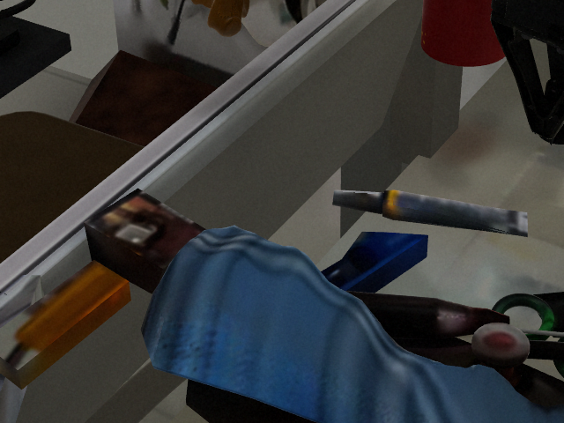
Guess the length of the silver-grey glue tube located at <497, 218>. [inches] Just the number.
Answer:
3.5
Any idea how wide the silver-grey glue tube located at <497, 218> is? [inches] Just the number.
Answer:
0.6
I'd like the distance from the camera to the silver-grey glue tube located at <497, 218>. [inches] Just the number.
Answer:
24.7
